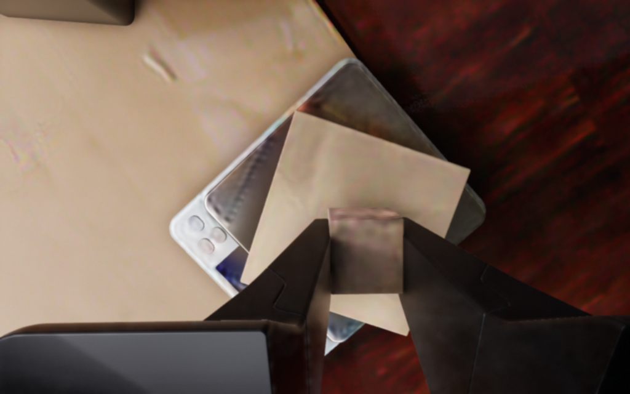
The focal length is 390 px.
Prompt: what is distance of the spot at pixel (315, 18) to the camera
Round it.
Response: 0.20 m

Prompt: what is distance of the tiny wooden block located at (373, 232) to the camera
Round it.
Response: 0.09 m

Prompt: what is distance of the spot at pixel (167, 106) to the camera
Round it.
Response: 0.20 m

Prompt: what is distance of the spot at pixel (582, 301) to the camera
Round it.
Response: 0.22 m

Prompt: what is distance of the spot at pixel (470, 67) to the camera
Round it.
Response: 0.20 m

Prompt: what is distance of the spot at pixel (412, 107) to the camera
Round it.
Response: 0.21 m

